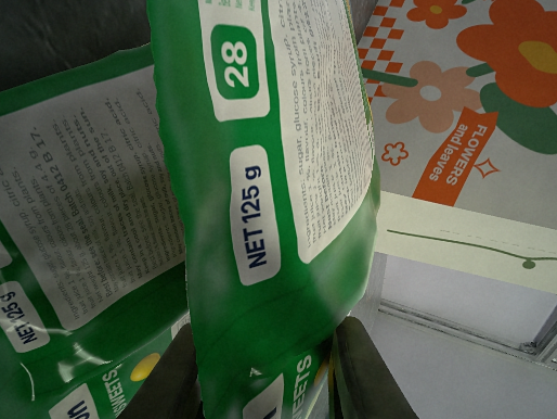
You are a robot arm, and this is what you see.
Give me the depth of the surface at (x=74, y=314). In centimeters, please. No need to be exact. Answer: About 11 cm.
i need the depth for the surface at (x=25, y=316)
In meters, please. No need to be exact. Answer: It's about 0.10 m away.
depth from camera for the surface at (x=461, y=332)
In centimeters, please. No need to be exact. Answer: Maybe 108 cm.
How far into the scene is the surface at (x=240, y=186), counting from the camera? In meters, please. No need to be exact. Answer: Its depth is about 0.06 m.
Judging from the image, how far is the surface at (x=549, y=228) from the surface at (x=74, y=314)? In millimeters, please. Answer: About 233 mm, straight-line.
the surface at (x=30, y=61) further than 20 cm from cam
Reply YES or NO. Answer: NO
